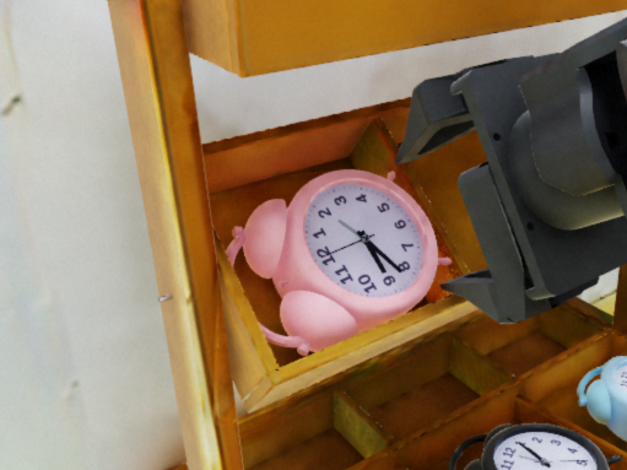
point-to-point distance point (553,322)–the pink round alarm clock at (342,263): 405 mm
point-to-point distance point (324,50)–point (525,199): 103 mm
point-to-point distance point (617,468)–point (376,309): 280 mm
